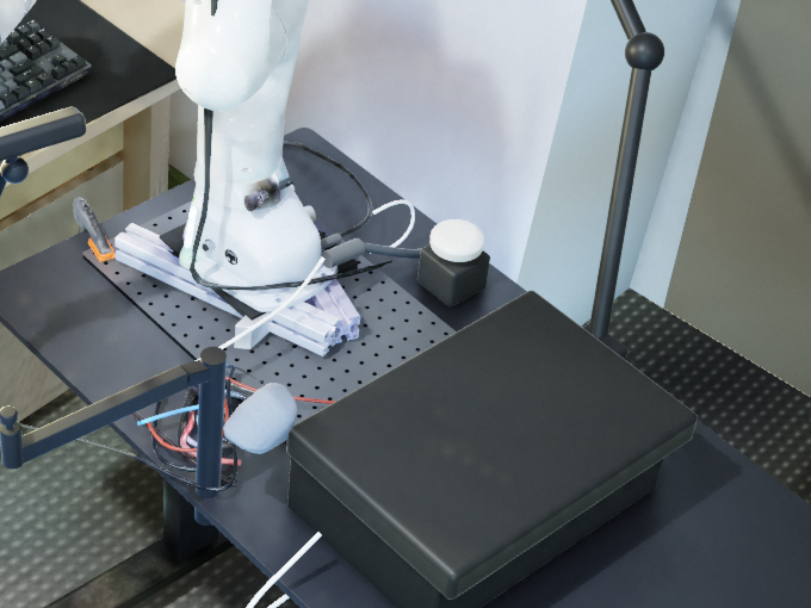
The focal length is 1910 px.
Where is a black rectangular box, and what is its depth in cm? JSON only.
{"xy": [478, 440], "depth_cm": 221.8}
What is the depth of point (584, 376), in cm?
230.9
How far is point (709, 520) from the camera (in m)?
2.34
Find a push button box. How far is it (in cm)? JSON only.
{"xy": [457, 240], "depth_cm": 254.2}
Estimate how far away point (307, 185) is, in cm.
275.6
